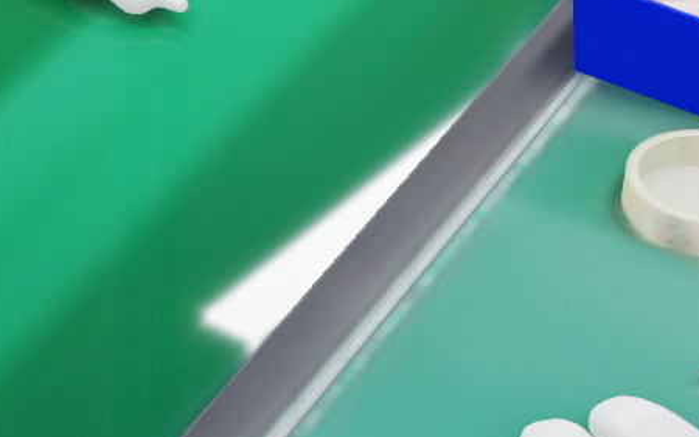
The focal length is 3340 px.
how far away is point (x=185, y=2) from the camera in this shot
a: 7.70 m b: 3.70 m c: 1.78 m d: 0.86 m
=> c
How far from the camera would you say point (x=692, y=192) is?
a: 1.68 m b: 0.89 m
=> a
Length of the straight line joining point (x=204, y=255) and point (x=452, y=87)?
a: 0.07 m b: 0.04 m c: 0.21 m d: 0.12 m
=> c
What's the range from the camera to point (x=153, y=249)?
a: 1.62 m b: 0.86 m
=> a
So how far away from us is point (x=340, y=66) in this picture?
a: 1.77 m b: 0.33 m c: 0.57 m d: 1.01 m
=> a
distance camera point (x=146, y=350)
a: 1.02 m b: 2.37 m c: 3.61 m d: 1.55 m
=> d
